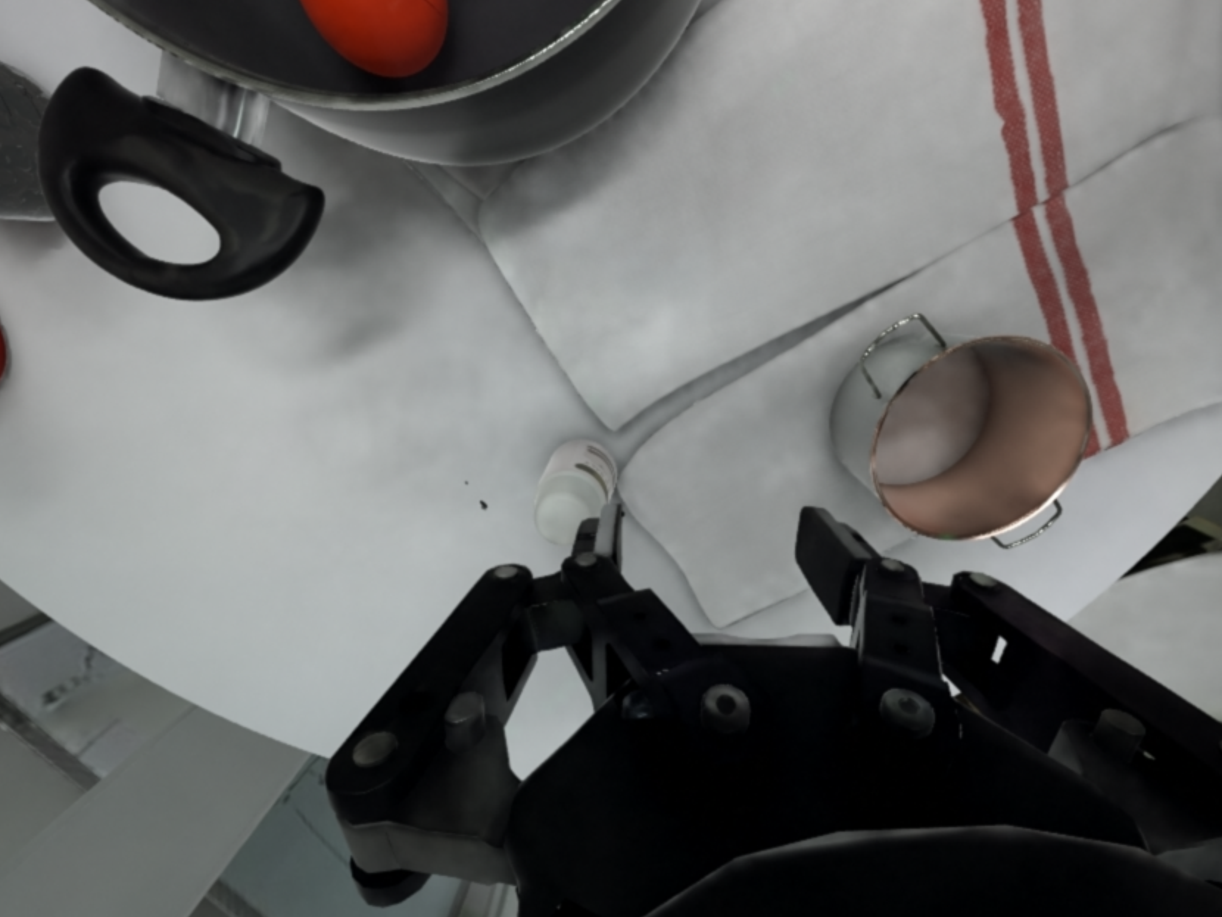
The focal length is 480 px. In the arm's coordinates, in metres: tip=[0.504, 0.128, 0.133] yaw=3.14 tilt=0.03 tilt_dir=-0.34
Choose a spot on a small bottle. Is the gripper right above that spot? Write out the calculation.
Small bottle: at (585, 464)
Going straight down, the gripper lands at: (685, 437)
Gap right in the picture ~ -0.055 m
Gap up in the picture ~ -0.007 m
Picture right, in the arm's axes = (cos(yaw), sin(yaw)) = (cos(3.14), sin(3.14)) = (-1.000, 0.002)
Picture up, in the arm's axes = (-sin(yaw), cos(yaw)) = (-0.002, -1.000)
Move = gap right * picture right + gap up * picture up = -0.055 * (-1.000, 0.002) + (-0.007) * (-0.002, -1.000) = (0.055, 0.007) m
Goal = tip + move = (0.504, 0.128) + (0.055, 0.007) = (0.559, 0.135) m
Distance to move = sqrt(0.055**2 + 0.007**2) = 0.055 m
Lined up (within 0.02 m)? 0.055 >= 0.02, so no
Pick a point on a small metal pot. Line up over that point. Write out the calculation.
Small metal pot: at (1016, 445)
Going straight down, the gripper lands at: (685, 437)
Gap right in the picture ~ 0.168 m
Gap up in the picture ~ 0.008 m
Picture right, in the arm's axes = (cos(yaw), sin(yaw)) = (cos(3.14), sin(3.14)) = (-1.000, 0.002)
Picture up, in the arm's axes = (-sin(yaw), cos(yaw)) = (-0.002, -1.000)
Move = gap right * picture right + gap up * picture up = 0.168 * (-1.000, 0.002) + 0.008 * (-0.002, -1.000) = (-0.168, -0.008) m
Goal = tip + move = (0.504, 0.128) + (-0.168, -0.008) = (0.336, 0.120) m
Distance to move = sqrt((-0.168)**2 + (-0.008)**2) = 0.168 m
Lined up before moving (within 0.02 m)? 0.168 >= 0.02, so no
